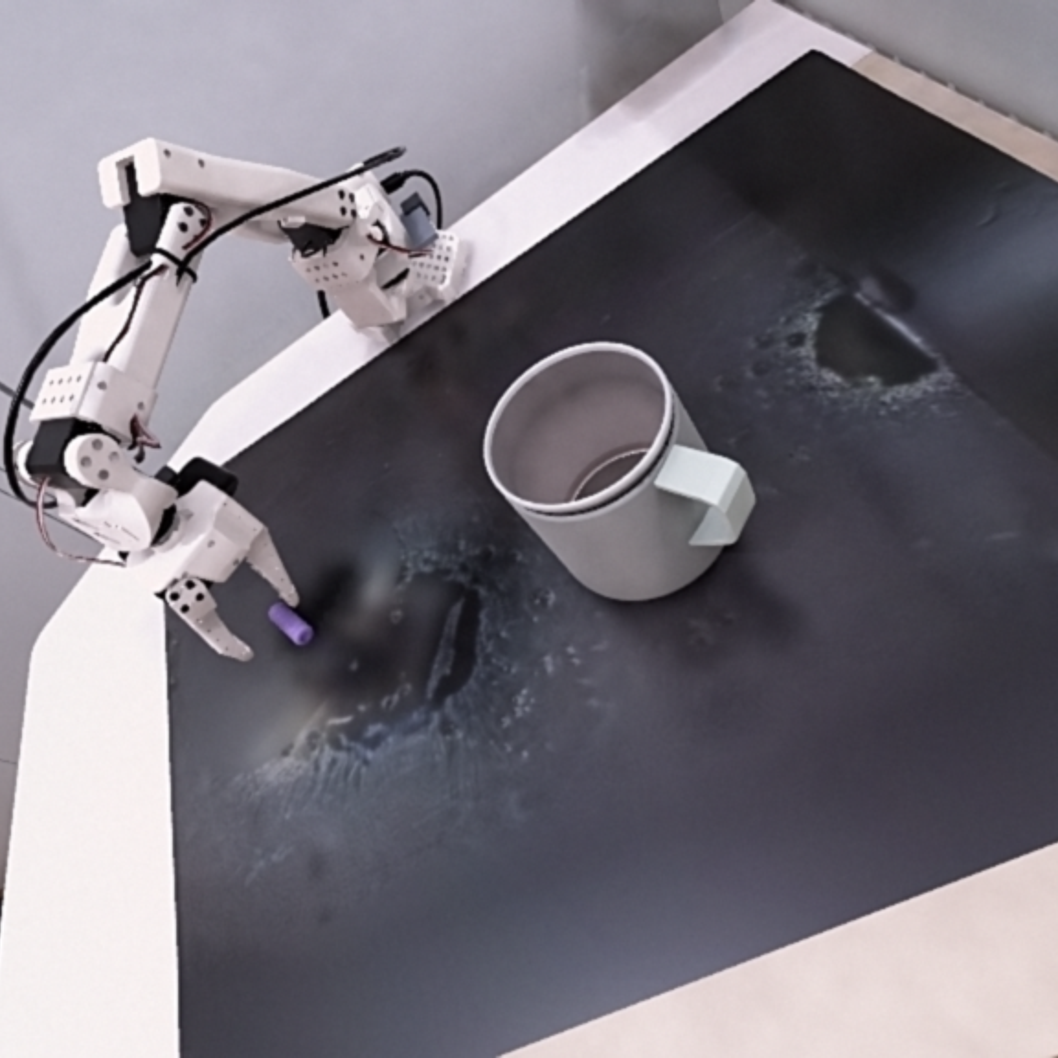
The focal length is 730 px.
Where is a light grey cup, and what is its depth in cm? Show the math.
Pixel: (592, 406)
Edges: (530, 369), (701, 574)
Size in pixels = sqrt((701 - 530)^2 + (574 - 369)^2) = 267 px
Physical size: about 12.8 cm
Depth = focal length * physical size / size in pixels = 730 * 12.8 / 267 = 35.0 cm
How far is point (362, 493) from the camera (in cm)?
51.4
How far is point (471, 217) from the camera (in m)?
0.60
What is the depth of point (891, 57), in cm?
45.5
